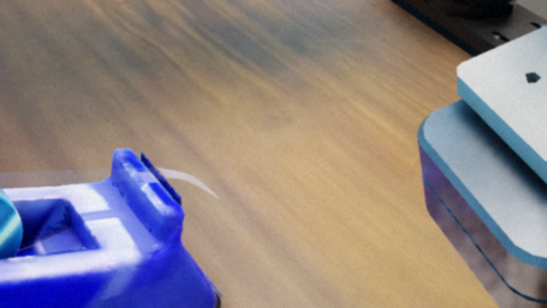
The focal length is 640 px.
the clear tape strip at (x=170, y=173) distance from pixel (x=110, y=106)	15 centimeters
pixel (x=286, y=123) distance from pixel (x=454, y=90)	12 centimeters
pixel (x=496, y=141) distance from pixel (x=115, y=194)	17 centimeters
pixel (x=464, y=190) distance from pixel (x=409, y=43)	38 centimeters
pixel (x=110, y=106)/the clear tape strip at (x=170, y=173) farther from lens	pixel (x=110, y=106)
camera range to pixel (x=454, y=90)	43 centimeters
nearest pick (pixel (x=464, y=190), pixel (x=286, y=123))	pixel (x=464, y=190)
